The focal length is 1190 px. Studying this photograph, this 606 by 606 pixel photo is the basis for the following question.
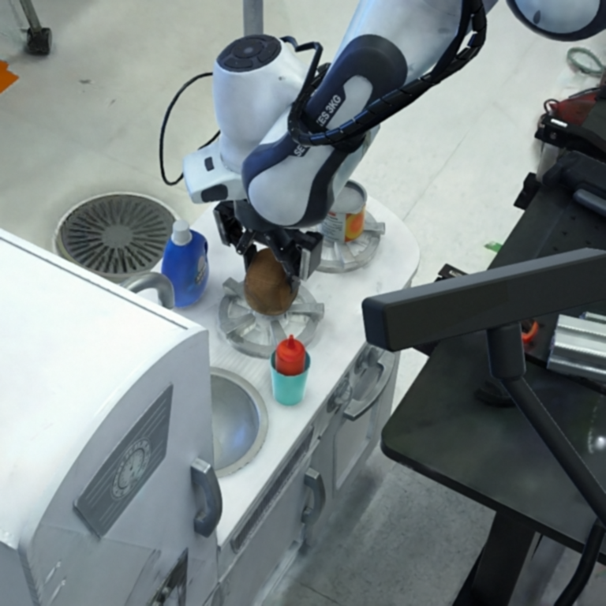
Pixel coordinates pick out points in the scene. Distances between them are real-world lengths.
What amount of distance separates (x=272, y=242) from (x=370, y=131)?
0.745 ft

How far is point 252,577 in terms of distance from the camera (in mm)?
1533

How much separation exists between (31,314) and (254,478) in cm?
43.4

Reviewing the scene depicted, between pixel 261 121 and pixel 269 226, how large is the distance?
0.540 feet

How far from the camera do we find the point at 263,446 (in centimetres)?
142.1

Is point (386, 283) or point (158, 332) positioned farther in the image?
point (386, 283)

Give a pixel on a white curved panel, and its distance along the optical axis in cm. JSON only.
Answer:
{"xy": [125, 549], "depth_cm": 107.6}

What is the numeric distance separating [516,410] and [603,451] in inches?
3.32

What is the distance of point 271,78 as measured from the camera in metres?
1.218

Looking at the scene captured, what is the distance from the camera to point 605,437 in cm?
107.2

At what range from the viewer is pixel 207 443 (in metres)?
1.157

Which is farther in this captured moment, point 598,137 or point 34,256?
point 598,137

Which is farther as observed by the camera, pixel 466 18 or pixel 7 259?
pixel 7 259

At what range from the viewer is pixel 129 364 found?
1.018 meters

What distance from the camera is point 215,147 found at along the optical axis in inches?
53.11

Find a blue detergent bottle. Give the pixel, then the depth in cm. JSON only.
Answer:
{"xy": [180, 262], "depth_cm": 149.0}

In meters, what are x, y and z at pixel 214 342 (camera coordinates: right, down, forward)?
(-0.113, 0.050, 1.520)

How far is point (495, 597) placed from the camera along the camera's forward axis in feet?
5.464

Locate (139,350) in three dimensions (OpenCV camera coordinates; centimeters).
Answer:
(-14.1, 4.1, 102.8)
